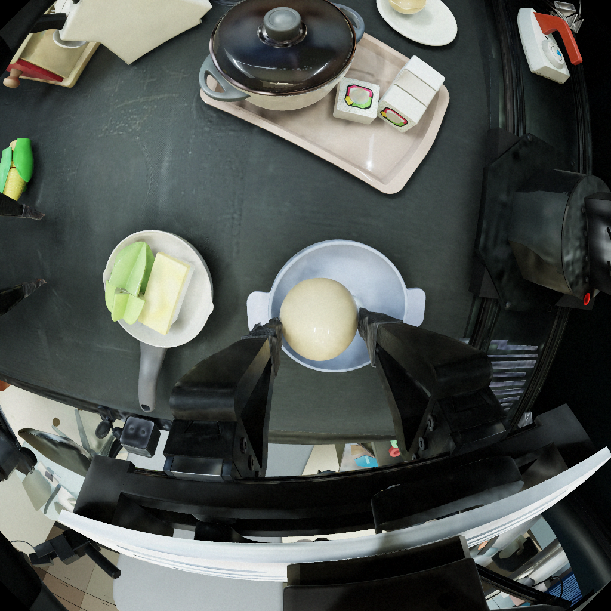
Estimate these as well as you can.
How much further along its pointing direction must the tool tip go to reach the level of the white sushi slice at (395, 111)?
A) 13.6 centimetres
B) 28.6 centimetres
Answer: A) 13.6 centimetres
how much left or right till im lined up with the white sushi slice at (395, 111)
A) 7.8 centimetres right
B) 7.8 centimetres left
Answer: A) 7.8 centimetres right
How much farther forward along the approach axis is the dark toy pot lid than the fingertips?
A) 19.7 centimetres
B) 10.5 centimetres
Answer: B) 10.5 centimetres
